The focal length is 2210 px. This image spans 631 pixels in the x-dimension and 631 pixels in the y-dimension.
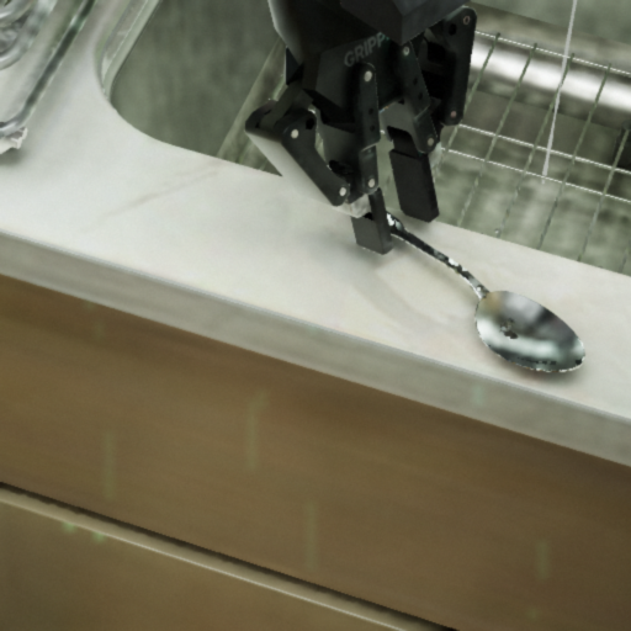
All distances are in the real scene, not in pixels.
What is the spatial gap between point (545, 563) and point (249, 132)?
30.5 centimetres

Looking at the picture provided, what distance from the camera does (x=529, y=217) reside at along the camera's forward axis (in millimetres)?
1476

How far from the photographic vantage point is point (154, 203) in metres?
1.127

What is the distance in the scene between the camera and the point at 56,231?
1112 millimetres

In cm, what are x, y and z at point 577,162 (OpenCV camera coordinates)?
(17.9, -10.5, 151.2)

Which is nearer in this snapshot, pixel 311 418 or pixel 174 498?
pixel 311 418

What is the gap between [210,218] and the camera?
1122mm

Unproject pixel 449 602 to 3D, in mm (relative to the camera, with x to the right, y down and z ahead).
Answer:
(75, 160, 1239)

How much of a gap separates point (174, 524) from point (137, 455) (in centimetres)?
6.0

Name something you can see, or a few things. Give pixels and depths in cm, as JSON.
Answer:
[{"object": "metal spoon", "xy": [521, 333], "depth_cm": 107.9}, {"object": "sink rack", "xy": [619, 155], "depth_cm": 147.1}]

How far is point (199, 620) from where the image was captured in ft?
4.367

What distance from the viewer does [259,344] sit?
1.105 meters

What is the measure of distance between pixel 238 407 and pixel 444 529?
13.0cm

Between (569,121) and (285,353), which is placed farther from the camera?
(569,121)

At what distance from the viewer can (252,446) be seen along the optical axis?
119.5 centimetres

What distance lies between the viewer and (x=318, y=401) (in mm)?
1146

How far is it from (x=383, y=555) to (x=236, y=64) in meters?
0.373

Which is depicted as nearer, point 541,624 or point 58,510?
point 541,624
